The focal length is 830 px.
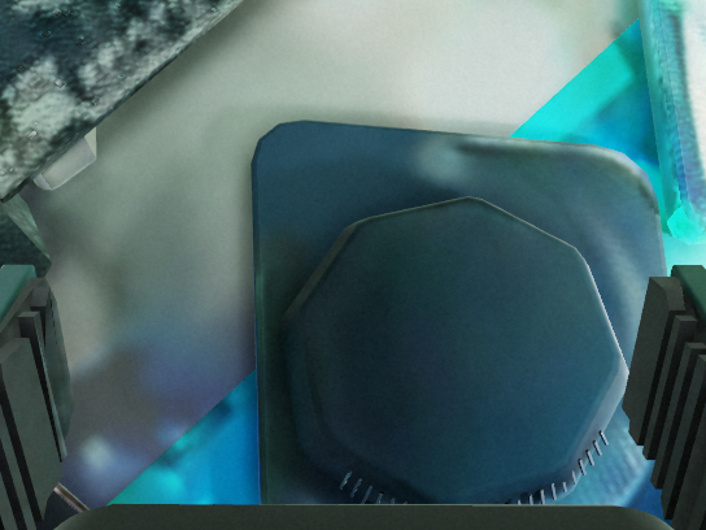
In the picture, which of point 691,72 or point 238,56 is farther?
point 238,56

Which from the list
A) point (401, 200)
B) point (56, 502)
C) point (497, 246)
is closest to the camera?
point (56, 502)

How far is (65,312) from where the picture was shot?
273mm

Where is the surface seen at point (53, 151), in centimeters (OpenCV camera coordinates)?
(-9.6, -3.7, 26.7)

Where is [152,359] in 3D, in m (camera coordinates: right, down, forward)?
(-0.065, 0.030, 0.267)

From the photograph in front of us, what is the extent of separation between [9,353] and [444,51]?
0.250 metres

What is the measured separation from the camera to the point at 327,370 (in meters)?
0.242

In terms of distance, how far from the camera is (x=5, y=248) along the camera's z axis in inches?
10.19

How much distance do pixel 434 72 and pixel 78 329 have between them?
0.516 ft

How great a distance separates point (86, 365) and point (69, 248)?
4.2 cm

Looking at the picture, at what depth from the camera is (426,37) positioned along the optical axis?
318 mm

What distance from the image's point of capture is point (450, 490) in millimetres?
229

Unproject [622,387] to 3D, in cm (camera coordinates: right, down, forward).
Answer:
(8.2, 3.7, 25.2)

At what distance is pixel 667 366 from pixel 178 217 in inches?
8.26

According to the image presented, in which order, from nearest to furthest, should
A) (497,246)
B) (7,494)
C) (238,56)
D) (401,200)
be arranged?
1. (7,494)
2. (497,246)
3. (401,200)
4. (238,56)

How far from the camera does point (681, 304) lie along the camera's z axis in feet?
0.342

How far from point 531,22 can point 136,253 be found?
0.173 meters

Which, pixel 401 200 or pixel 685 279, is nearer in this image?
pixel 685 279

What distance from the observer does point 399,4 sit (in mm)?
324

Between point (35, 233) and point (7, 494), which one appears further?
point (35, 233)

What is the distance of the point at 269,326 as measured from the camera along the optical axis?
263mm

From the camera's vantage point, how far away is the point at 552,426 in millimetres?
236

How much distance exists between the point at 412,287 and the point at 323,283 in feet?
0.088
